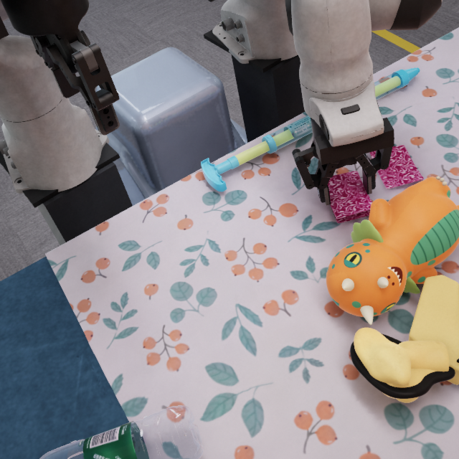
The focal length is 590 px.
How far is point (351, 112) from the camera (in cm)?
68.5
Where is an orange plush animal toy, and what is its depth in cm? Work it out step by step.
Pixel: (412, 229)
Edge pixels: (343, 309), (448, 187)
Size in pixels = √((448 − 343)² + (309 − 187)²) = 161 px
True size ≈ 20.8 cm
Distance = focal length × true size / size in pixels = 590 × 20.8 / 161 = 76.2 cm
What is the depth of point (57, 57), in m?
0.562
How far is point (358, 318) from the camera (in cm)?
74.8
